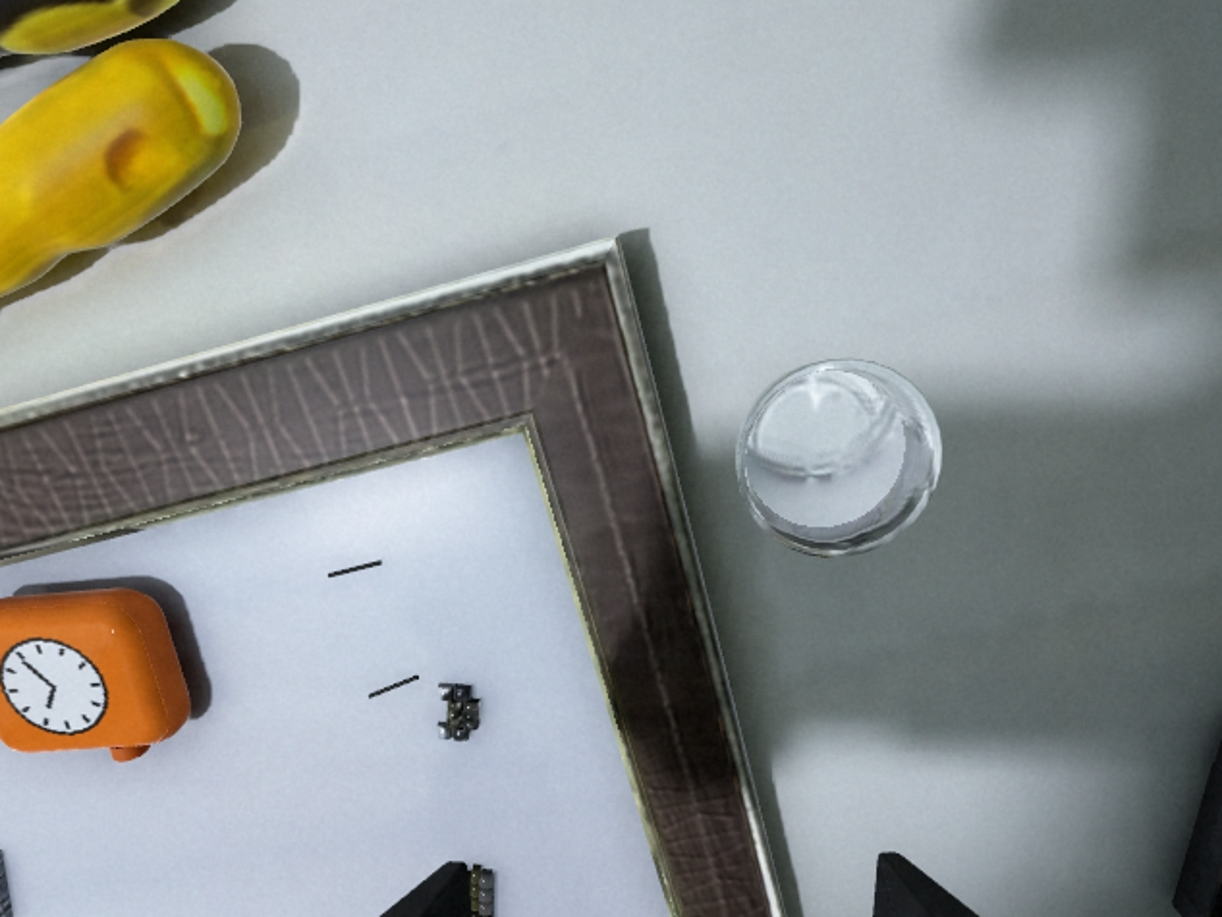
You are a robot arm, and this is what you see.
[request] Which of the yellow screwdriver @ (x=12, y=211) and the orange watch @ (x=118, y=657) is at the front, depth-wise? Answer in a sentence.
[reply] It looks like the yellow screwdriver is nearer.
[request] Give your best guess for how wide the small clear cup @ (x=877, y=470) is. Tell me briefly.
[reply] Approximately 3.8cm.
